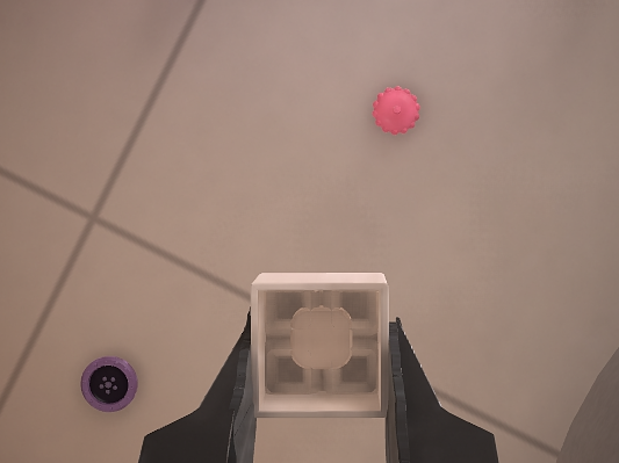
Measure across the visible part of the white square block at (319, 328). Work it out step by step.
True size ≈ 2.3 cm
Endpoints: (319, 272), (319, 417)
Size in pixels = 417 − 272 = 145 px
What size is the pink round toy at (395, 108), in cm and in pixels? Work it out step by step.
True size ≈ 2.7 cm
Endpoints: (393, 134), (398, 86)
Size in pixels = √((398 − 393)² + (134 − 86)²) = 48 px
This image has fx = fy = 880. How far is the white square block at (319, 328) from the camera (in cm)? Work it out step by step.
Distance from the camera = focal length × true size ÷ size in pixels = 880 × 2.3 ÷ 145 = 14.0 cm
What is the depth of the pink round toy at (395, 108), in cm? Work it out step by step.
Distance from the camera = focal length × true size ÷ size in pixels = 880 × 2.7 ÷ 48 = 49.5 cm
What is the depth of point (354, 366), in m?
0.147
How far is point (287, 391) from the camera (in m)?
0.144
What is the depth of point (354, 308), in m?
0.146
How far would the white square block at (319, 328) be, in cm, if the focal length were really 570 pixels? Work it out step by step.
Distance from the camera = focal length × true size ÷ size in pixels = 570 × 2.3 ÷ 145 = 9.0 cm
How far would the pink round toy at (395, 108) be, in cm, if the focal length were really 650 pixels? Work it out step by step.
Distance from the camera = focal length × true size ÷ size in pixels = 650 × 2.7 ÷ 48 = 36.6 cm
